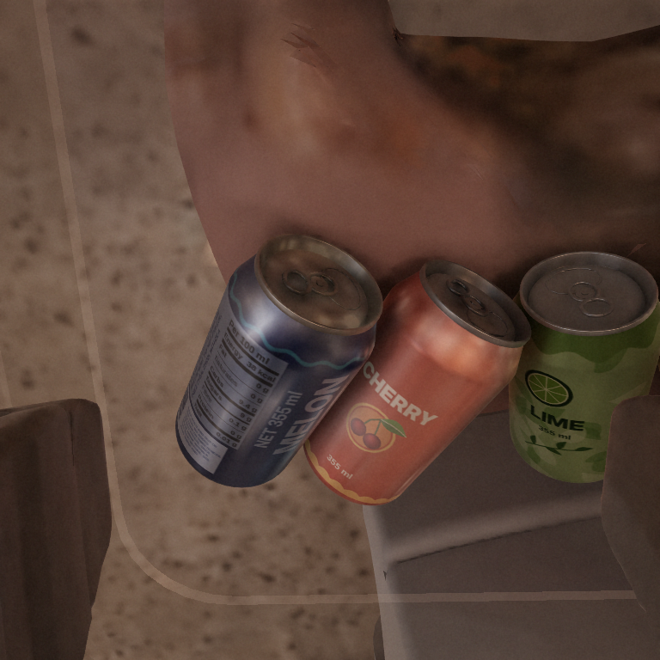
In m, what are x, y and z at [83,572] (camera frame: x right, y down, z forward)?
(-0.035, 0.034, 0.068)

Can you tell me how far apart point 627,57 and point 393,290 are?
0.180 metres

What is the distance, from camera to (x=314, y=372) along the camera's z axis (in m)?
0.178

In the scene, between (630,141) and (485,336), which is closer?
(485,336)

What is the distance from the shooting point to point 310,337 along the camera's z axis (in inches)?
6.76

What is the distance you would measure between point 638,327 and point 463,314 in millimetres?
71

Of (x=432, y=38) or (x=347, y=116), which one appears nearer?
(x=347, y=116)

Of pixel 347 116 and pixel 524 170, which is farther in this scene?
pixel 524 170

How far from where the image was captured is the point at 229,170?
0.670 ft

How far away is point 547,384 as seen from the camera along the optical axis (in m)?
0.220

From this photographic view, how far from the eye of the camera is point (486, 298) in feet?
0.724

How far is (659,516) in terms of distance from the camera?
2.75 inches

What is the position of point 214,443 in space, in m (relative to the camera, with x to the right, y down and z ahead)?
(-0.052, 0.051, 0.217)

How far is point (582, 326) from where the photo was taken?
0.665 ft

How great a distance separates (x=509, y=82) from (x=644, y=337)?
6.26 inches

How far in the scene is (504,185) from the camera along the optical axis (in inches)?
8.90

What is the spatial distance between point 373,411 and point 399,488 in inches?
2.12
